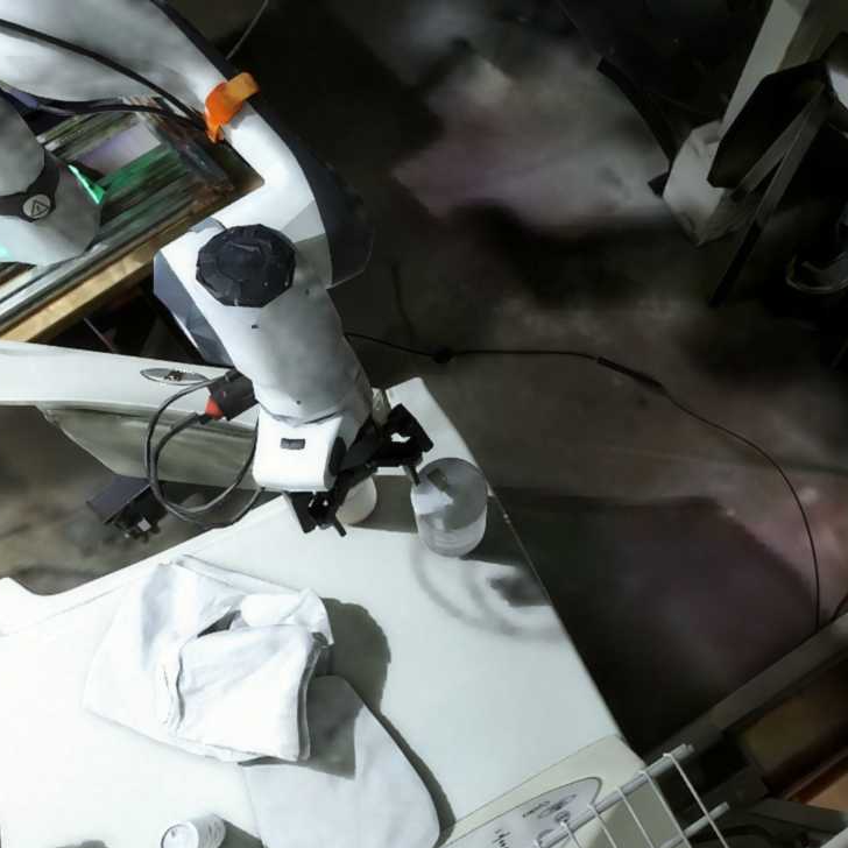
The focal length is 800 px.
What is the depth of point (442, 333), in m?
2.117
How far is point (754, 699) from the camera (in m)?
1.830
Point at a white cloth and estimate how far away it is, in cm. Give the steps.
Location: (162, 652)
Endpoints: (189, 752), (236, 572)
Size in pixels = √((236 − 189)² + (752 − 572)²) = 186 px
Physical size ≈ 20.3 cm
Depth = focal length × physical size ÷ size in pixels = 800 × 20.3 ÷ 186 = 87.3 cm
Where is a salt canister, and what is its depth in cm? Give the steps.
Location: (461, 516)
Endpoints: (413, 507), (486, 507)
Size in pixels = 486 − 413 = 73 px
Physical size ≈ 8.0 cm
Depth = focal length × physical size ÷ size in pixels = 800 × 8.0 ÷ 73 = 87.7 cm
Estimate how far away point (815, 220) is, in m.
2.348
